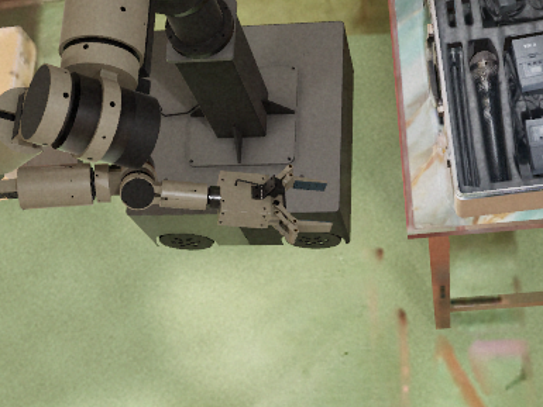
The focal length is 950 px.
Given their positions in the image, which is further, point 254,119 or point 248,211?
point 254,119

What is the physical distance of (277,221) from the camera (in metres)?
1.533

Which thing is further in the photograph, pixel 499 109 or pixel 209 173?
pixel 209 173

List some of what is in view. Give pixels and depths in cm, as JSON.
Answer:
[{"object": "grey bodypack", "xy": [539, 59], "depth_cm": 161.9}]

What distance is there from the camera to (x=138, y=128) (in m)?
1.302

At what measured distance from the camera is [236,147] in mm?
2208

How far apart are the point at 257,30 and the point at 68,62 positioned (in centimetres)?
110.4

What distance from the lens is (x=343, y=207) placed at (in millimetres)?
2234

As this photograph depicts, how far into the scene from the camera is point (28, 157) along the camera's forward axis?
1.367 meters

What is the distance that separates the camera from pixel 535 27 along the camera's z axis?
1.633m

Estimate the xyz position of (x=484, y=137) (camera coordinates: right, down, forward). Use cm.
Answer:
(35.3, -11.0, 158.2)

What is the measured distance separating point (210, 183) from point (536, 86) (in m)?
0.871

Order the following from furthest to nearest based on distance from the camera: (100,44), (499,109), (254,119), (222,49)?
(254,119), (222,49), (499,109), (100,44)

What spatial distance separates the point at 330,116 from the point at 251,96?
9.47 inches

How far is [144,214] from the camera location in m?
2.242

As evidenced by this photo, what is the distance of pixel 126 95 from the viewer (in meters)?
1.308

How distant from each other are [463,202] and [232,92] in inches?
26.88

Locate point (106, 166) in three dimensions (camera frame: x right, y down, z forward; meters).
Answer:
(-0.263, -0.058, 1.528)
